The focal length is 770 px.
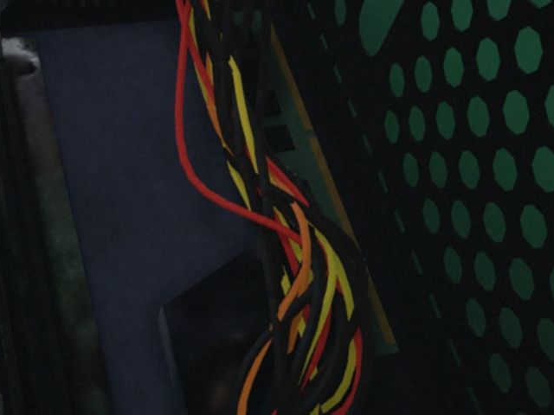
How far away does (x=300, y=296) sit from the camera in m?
0.200

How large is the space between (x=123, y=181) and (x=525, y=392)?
0.129 metres

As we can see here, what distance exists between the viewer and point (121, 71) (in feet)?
0.845

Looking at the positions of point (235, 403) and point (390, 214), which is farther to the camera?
point (390, 214)

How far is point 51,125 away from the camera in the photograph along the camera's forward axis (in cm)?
23.9

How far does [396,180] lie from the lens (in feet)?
0.754

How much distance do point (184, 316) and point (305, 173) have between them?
70 mm

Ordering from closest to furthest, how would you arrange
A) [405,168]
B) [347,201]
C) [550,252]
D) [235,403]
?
[550,252], [235,403], [347,201], [405,168]

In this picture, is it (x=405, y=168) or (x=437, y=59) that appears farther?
(x=405, y=168)

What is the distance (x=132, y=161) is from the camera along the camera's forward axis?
0.242 m

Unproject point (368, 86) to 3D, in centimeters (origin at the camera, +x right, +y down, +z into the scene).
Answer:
(2.8, -3.7, 23.7)

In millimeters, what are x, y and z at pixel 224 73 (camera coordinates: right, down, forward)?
(-15, -38, 218)

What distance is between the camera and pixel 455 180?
0.200 metres

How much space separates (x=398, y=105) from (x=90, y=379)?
4.48 inches

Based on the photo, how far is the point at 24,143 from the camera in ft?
0.767

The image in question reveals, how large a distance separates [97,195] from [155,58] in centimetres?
5.8

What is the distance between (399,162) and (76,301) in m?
0.100

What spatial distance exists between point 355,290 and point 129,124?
98 mm

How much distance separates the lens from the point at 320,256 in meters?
0.201

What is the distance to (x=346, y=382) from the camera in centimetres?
21.0

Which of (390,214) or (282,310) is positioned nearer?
(282,310)

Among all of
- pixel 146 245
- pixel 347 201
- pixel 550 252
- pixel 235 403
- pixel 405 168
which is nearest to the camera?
pixel 550 252

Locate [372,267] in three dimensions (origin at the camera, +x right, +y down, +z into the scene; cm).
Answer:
(3.0, 1.9, 24.2)
